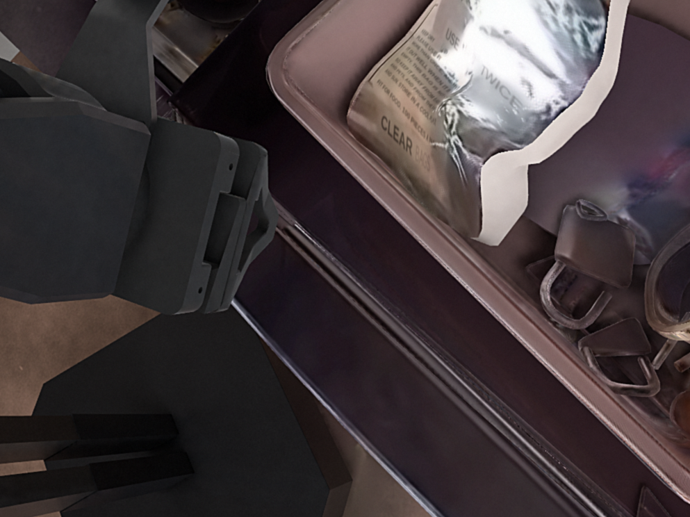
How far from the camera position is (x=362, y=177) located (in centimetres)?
35.0

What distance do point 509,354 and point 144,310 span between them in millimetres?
1569

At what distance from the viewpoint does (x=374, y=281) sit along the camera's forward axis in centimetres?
43.5

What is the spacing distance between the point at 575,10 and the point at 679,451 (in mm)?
231

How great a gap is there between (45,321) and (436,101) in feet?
5.938

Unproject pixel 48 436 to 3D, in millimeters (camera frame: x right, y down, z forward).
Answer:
(-488, 292, 1037)

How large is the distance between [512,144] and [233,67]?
0.255 metres

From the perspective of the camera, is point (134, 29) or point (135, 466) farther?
point (135, 466)

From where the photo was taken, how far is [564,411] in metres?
0.385

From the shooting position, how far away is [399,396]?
1.354 feet

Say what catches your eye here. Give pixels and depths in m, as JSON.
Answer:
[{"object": "plastic bag", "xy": [508, 78], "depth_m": 0.349}, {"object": "padlock", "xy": [626, 340], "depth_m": 0.354}]

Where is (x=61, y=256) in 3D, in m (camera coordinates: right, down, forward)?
(-0.079, -0.001, 0.175)

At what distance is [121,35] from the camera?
220mm

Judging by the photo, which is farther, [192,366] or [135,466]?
[192,366]

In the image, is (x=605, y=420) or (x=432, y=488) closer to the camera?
(x=605, y=420)

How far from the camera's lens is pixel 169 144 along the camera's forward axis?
0.712ft

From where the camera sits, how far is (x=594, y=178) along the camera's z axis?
38.3 cm

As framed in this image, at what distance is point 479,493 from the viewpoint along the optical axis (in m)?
0.387
